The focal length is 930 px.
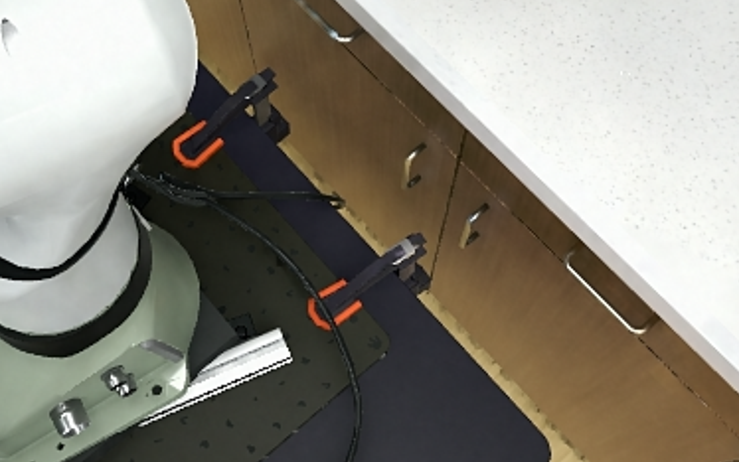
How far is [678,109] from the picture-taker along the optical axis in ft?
2.84

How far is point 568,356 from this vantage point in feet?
4.05

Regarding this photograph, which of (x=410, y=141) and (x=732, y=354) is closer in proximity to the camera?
(x=732, y=354)

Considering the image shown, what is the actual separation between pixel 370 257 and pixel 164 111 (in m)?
0.40

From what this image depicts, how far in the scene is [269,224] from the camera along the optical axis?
0.79m

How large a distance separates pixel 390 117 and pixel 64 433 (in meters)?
0.64

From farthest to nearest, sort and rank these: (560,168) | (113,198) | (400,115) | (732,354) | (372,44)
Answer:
(400,115)
(372,44)
(560,168)
(732,354)
(113,198)

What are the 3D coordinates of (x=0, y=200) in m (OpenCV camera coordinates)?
(-0.156, -0.013, 0.391)

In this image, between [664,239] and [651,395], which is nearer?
[664,239]

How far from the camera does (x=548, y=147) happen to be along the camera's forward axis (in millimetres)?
854

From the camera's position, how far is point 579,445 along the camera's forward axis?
148.9cm

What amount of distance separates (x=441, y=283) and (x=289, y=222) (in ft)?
2.39

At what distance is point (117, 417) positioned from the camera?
680 millimetres

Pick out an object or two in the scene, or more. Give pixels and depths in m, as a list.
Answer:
- brown cabinet door [591,366]: 1.186 m

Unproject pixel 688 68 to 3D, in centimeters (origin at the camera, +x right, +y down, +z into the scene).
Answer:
(29.9, -15.3, 88.0)

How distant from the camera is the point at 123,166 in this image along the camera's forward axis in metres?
0.43

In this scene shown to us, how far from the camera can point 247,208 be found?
0.79 m

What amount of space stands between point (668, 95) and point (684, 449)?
0.47 meters
